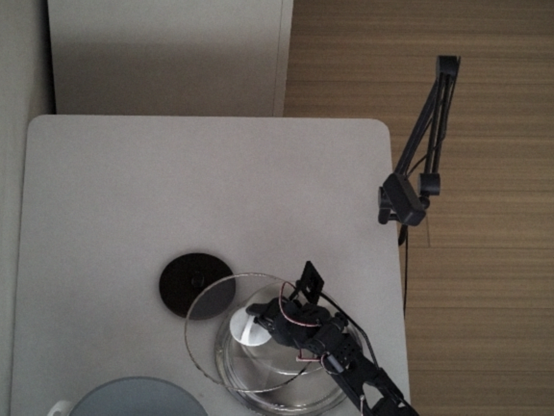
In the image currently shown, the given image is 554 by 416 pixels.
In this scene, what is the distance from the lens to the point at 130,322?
273.0 cm

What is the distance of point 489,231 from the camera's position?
12.328ft

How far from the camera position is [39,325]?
271.7cm

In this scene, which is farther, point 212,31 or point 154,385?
point 212,31

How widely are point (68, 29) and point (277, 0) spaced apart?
386 millimetres

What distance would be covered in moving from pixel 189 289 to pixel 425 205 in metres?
0.587

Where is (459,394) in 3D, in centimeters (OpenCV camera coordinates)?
(36.7, 37.5, 352.8)

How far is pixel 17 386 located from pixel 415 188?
4.550 ft

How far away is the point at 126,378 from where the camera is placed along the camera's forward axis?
97.68 inches

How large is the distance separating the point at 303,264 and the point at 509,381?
896 millimetres

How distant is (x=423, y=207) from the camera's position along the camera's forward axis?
2.288 metres

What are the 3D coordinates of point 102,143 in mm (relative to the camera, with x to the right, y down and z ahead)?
(-292, -109, 2923)

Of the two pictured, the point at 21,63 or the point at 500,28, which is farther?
the point at 500,28

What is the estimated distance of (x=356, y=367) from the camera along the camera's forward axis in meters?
2.365

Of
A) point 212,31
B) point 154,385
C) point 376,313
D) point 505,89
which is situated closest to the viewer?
point 154,385

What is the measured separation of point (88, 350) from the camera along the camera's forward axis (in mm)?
2697

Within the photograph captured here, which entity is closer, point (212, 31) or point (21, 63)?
point (21, 63)

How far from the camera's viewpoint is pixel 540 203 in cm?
380.7

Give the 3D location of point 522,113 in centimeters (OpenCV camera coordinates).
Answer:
(55.4, -21.4, 394.7)

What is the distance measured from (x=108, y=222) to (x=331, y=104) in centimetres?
119.5

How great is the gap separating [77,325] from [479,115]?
148.9cm

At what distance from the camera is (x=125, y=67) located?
129.16 inches

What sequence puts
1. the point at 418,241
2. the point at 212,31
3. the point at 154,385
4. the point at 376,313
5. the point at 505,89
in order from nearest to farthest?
the point at 154,385 < the point at 376,313 < the point at 212,31 < the point at 418,241 < the point at 505,89
